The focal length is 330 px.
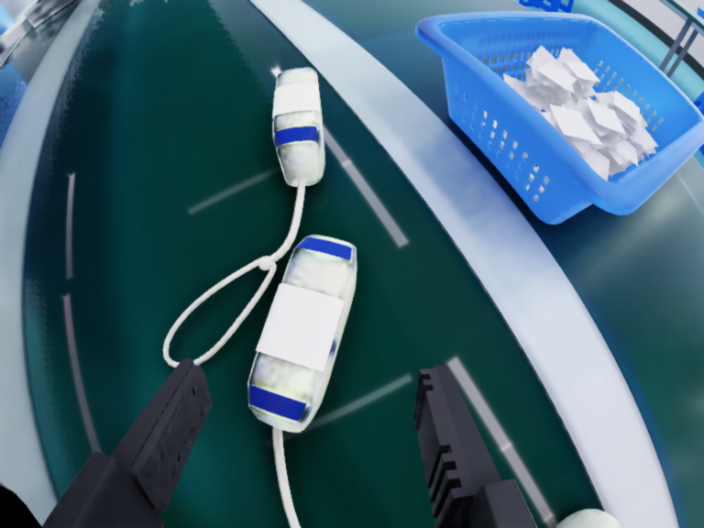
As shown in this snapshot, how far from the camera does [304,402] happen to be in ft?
0.369

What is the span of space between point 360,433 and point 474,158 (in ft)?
0.581

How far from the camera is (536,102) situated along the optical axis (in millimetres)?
198

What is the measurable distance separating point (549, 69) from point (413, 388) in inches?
9.50

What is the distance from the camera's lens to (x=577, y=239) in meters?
0.175

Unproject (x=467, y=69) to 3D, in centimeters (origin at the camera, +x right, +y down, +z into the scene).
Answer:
(5.7, -9.7, 13.7)

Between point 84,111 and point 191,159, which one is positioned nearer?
point 191,159

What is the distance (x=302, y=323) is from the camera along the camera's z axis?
12.3cm

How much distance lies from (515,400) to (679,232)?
0.216m

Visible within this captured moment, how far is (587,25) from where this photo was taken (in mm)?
192

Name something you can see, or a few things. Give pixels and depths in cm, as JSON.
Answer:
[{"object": "white rectangular label", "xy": [289, 335], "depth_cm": 12.1}, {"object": "blue plastic basket", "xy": [673, 134], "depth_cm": 17.3}]

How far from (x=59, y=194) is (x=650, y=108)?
53.2 centimetres

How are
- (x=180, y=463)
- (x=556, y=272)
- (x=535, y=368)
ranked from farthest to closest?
(x=556, y=272), (x=535, y=368), (x=180, y=463)

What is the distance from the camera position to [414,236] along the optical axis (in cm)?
17.9

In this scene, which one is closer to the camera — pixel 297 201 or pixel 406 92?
pixel 297 201

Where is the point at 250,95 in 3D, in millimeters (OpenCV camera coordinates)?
(-82, -136, 234)

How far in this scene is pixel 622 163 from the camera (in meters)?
0.178

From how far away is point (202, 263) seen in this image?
175mm
